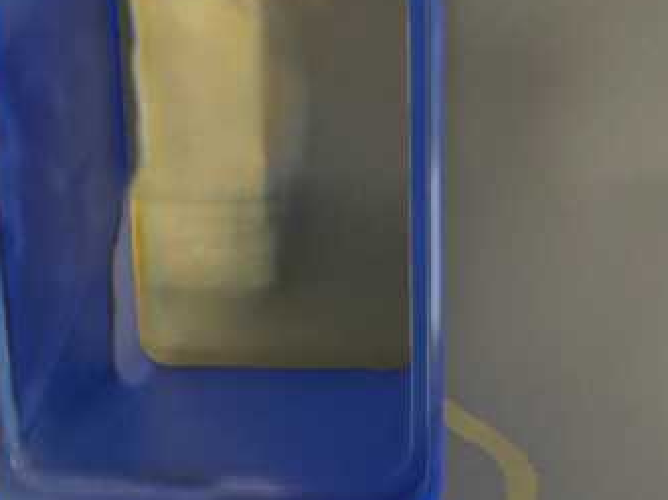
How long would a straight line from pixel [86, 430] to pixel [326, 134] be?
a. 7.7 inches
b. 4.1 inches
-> b
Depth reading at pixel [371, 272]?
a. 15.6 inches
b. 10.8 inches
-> b
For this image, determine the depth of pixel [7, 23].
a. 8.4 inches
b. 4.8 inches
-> a
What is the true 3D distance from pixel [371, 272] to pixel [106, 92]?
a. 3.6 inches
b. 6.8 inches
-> a
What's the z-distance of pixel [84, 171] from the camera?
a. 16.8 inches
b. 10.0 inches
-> b
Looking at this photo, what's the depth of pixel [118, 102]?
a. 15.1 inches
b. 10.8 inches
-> b
